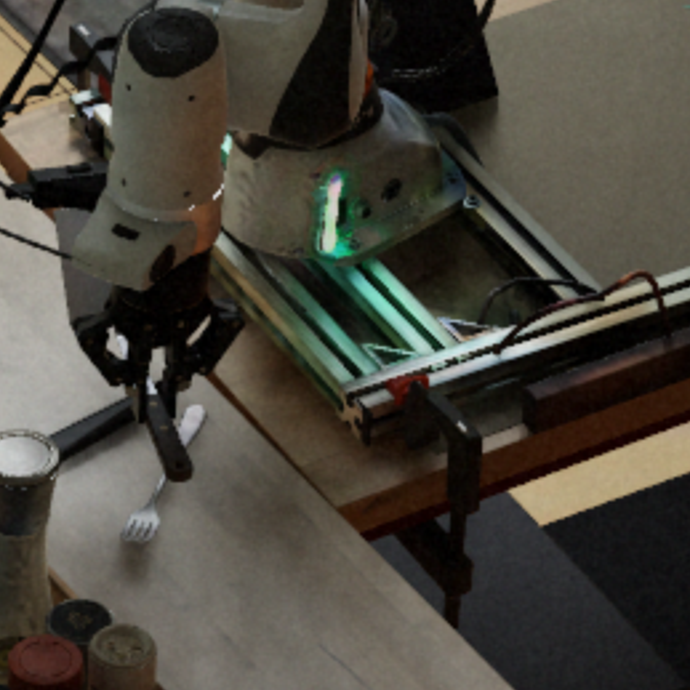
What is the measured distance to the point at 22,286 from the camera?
3.665 meters

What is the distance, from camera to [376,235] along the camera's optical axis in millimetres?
3657

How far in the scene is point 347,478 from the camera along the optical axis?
3486 mm

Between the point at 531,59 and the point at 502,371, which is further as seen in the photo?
the point at 531,59

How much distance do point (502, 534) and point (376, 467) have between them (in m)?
1.012

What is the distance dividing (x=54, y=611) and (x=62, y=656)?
9.0 centimetres

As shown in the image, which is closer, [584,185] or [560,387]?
[560,387]

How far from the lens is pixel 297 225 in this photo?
362.6 cm

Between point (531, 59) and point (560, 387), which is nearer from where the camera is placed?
point (560, 387)

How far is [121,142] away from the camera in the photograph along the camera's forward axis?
10.206ft

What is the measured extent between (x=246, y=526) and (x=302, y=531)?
0.046 m

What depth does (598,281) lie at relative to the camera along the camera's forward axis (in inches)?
145.62

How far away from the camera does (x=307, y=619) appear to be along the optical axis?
334.4 centimetres

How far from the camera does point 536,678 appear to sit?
4.323 meters

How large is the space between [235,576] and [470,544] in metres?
1.121

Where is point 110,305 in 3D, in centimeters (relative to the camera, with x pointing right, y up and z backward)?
(-18.0, 3.1, -323.1)

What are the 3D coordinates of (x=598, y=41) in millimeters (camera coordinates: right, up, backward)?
(239, 287, -3980)
